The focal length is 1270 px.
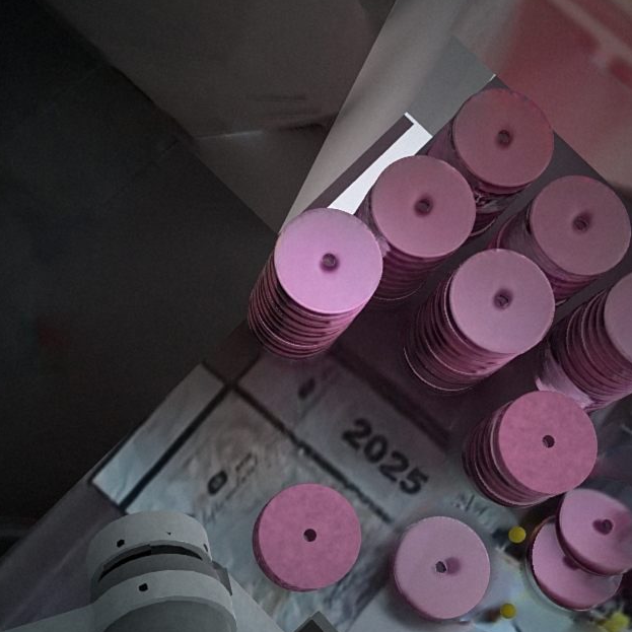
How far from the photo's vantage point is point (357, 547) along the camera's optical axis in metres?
1.07

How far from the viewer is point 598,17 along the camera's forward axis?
1.11 metres

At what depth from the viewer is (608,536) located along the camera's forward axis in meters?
1.13

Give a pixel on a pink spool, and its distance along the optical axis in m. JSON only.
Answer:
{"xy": [479, 300], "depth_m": 1.020}

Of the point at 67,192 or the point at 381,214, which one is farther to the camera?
the point at 67,192

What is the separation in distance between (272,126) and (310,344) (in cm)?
53.7

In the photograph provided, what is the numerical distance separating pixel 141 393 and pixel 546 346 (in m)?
0.72

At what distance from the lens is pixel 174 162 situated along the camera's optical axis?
5.956 ft

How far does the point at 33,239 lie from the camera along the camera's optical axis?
174.6cm

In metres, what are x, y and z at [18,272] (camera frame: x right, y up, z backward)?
(-0.405, 0.059, -1.729)

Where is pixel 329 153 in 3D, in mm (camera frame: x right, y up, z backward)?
(17, 204, -1600)

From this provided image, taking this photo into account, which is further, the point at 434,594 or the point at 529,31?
the point at 529,31

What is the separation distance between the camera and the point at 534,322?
1.02 metres

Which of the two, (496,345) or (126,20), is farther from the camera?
(126,20)

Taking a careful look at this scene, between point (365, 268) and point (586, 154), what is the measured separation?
352 mm

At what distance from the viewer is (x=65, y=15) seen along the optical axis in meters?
1.80

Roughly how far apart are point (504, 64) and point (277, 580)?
0.55 meters

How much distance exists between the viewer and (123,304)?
1746mm
